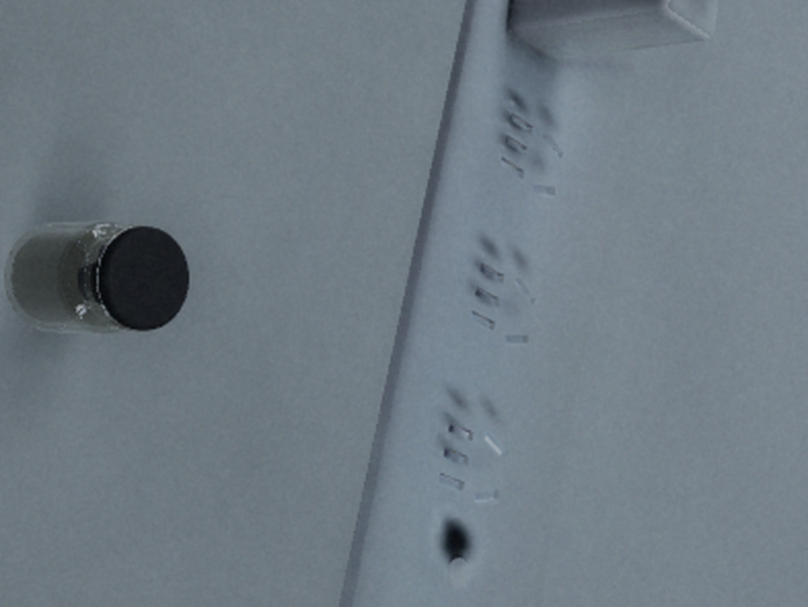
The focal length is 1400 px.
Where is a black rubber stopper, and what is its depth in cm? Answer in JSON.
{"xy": [128, 262], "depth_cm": 25.2}
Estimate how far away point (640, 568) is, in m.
0.426
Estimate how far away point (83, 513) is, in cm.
28.3
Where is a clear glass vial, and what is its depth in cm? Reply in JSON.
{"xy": [42, 297], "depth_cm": 26.2}
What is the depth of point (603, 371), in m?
0.414
